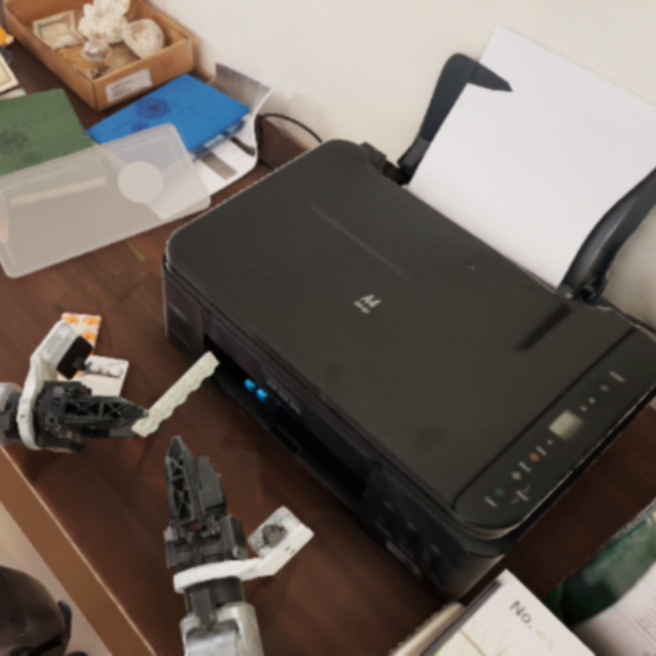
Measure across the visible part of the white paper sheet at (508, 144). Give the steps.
Actual size: about 20.7 cm
Edges: (449, 112), (614, 204)
Size in the image = sqrt((614 - 449)^2 + (204 - 112)^2) = 189 px
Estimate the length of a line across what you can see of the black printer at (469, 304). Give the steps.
Actual size: about 44.6 cm
Edges: (310, 150), (611, 442)
Size in the image = sqrt((611 - 310)^2 + (442 - 150)^2) = 419 px
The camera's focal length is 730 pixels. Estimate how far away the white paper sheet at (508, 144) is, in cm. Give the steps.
Distance from the camera = focal length * actual size / size in the image = 730 * 20.7 / 189 = 80.0 cm
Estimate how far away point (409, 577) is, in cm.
71.9
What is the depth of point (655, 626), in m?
0.56
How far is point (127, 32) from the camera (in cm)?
121.1
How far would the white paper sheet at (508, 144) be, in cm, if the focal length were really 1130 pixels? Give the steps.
Distance from the camera = focal length * actual size / size in the image = 1130 * 20.7 / 189 = 123.8 cm
